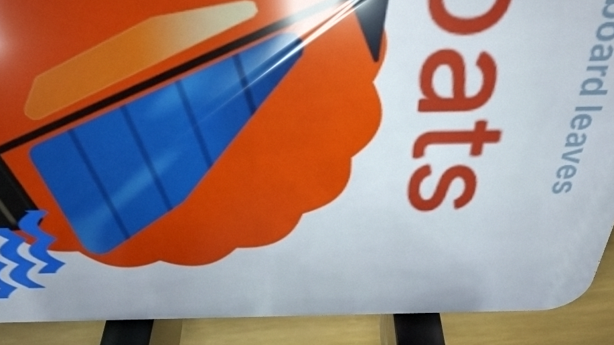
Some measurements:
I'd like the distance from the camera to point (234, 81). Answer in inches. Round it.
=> 3 inches, roughly.
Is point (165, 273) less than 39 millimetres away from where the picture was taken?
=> No
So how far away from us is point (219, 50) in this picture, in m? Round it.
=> Approximately 0.07 metres.
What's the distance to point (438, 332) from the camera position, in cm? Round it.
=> It's roughly 10 centimetres from the lens.
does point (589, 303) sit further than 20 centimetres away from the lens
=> No
